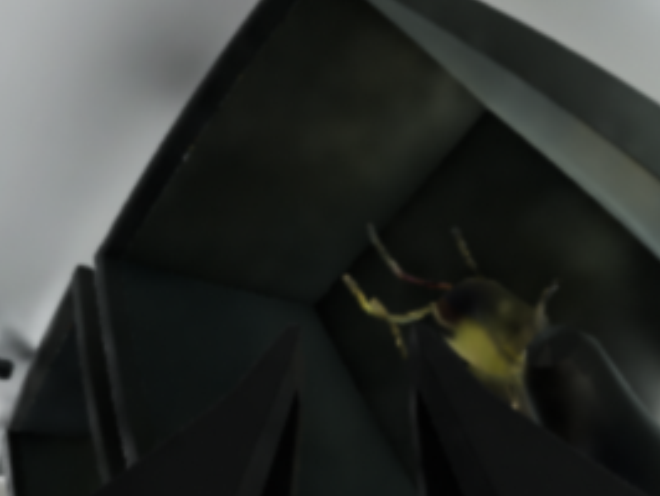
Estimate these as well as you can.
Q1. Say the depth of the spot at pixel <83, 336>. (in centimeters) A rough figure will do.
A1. 18 cm

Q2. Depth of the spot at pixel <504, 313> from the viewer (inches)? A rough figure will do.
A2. 6 in

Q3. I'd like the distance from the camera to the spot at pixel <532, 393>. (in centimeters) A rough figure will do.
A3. 7 cm

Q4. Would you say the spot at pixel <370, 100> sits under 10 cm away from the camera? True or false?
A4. false

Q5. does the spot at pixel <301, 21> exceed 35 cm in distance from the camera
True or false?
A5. false

